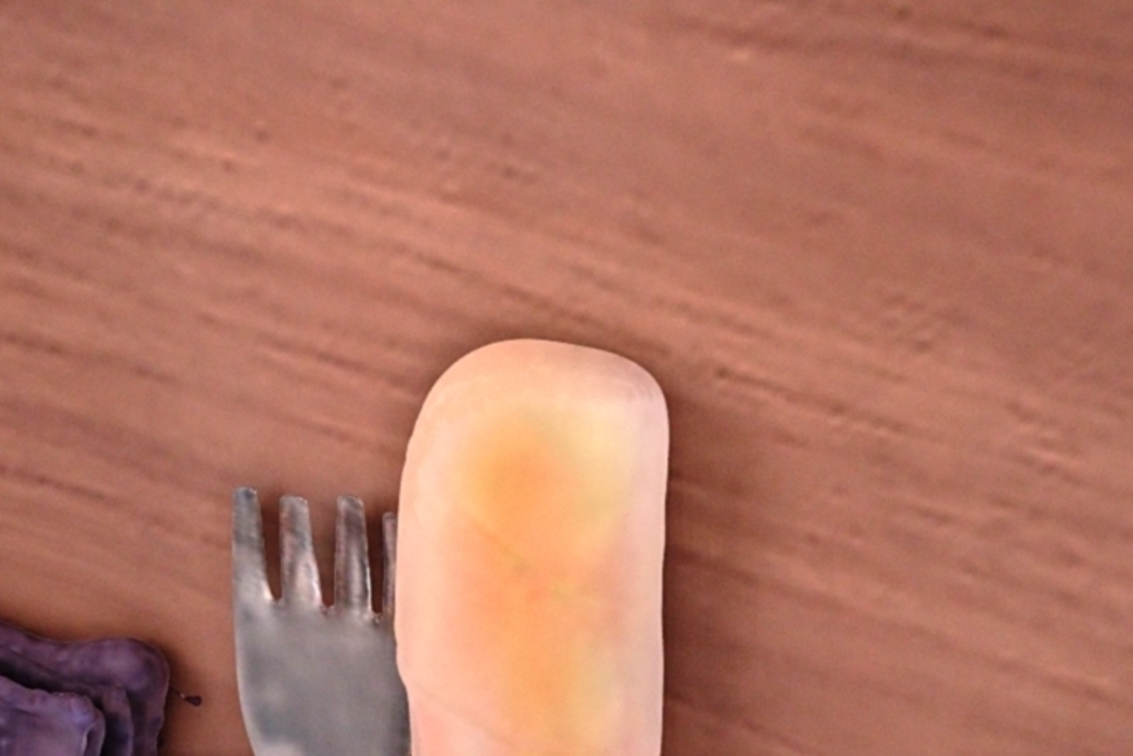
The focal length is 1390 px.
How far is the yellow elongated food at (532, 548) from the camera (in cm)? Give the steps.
True size ≈ 3.2 cm
Edges: (396, 545), (663, 551)
Size in pixels = √((663 - 396)² + (551 - 545)²) = 267 px
Distance = focal length · true size / size in pixels = 1390 · 3.2 / 267 = 16.7 cm
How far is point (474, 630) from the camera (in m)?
0.158
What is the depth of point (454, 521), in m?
0.157
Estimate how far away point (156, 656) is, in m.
0.193
